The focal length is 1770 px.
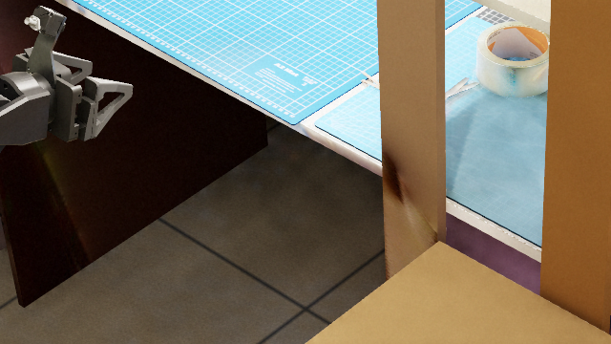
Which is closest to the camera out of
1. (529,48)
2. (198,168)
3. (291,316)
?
(529,48)

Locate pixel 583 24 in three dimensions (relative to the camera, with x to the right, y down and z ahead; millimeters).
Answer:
(266, -141, 1692)

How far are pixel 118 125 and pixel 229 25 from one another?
727 millimetres

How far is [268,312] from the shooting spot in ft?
9.740

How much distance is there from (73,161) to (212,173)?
36.1 cm

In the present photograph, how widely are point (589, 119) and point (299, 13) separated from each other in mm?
663

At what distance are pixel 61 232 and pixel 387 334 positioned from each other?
1.212 meters

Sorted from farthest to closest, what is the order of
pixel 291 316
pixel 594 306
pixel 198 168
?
pixel 198 168
pixel 291 316
pixel 594 306

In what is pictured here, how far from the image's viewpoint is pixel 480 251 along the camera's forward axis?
2.119 metres

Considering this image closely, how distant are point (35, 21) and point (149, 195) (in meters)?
1.289

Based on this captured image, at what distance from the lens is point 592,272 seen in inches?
73.35

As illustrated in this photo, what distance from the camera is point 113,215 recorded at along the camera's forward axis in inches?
121.41

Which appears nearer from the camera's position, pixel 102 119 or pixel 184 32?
pixel 102 119

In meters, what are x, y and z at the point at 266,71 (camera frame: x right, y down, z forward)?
(-0.049, -0.127, 2.228)

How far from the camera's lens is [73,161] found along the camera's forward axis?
295.4 centimetres

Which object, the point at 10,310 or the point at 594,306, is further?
the point at 10,310

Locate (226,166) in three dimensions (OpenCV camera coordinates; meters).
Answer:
(-0.146, -0.010, 3.265)

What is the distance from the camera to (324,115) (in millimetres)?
2148

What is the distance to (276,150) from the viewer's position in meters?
3.319

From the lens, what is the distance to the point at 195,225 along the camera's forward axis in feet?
10.361

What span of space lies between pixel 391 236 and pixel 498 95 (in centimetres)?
22.7

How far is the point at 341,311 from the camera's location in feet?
9.721

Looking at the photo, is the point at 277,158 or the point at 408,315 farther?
the point at 277,158
